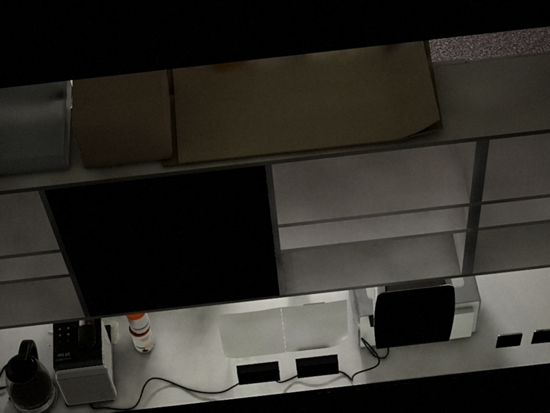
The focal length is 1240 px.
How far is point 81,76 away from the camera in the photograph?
2957 millimetres

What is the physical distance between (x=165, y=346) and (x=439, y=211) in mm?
1346

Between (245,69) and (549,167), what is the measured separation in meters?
0.939

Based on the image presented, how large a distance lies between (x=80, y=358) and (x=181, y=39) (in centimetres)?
168.0

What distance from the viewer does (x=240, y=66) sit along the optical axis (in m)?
3.506

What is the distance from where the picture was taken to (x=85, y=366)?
14.163 ft

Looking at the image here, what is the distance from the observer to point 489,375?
4.490 meters

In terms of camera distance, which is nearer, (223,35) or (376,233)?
(223,35)

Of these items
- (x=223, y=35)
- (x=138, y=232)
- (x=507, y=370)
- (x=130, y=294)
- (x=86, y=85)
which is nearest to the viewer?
(x=223, y=35)

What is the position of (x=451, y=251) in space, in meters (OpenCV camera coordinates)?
(0.564, 0.143, 3.951)

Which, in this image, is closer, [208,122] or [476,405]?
[208,122]

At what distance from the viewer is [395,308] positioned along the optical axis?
13.235 ft

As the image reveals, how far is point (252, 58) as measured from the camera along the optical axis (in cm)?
296.1

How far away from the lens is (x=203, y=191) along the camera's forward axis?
3.414m

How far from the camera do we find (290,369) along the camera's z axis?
4.507 meters

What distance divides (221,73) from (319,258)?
0.775 m

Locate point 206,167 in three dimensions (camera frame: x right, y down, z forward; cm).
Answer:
(-18.4, -10.5, 333.1)

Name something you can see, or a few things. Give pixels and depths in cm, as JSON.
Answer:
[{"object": "double wall socket", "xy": [328, 368], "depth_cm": 425.9}, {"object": "orange lidded canister", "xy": [134, 325], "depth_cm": 442.1}, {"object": "glass kettle jug", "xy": [24, 385], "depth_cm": 430.1}, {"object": "instruction sheet", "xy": [299, 334], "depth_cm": 411.5}]
